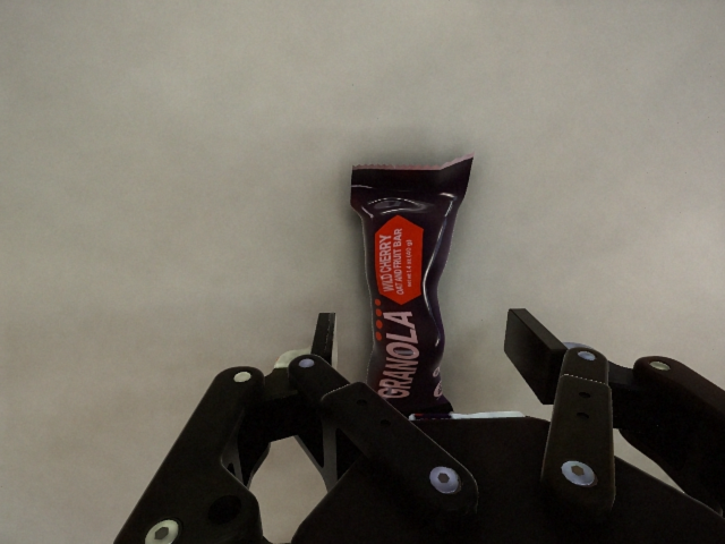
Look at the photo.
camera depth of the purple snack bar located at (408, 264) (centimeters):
16
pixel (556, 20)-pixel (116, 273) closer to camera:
pixel (556, 20)
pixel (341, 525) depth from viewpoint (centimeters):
7
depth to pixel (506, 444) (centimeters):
9
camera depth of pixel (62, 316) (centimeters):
19
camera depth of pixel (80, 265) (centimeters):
18
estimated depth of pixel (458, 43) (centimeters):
14
